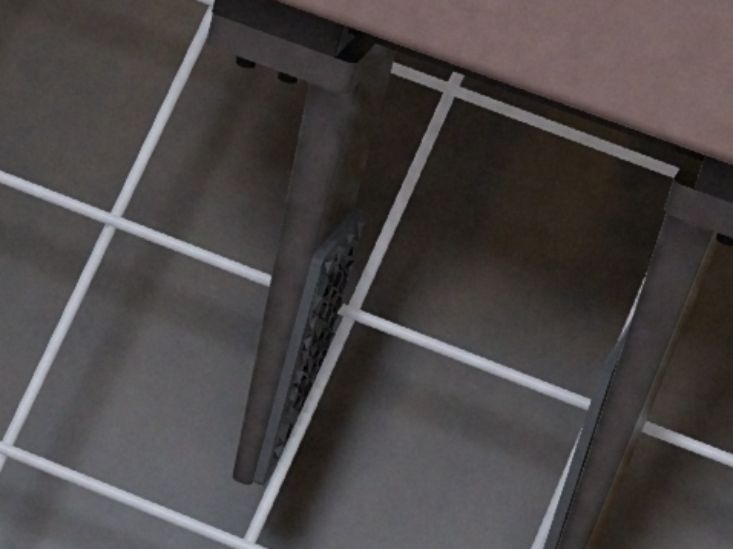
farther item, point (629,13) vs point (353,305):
point (353,305)
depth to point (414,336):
0.620 metres
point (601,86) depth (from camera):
0.547 metres
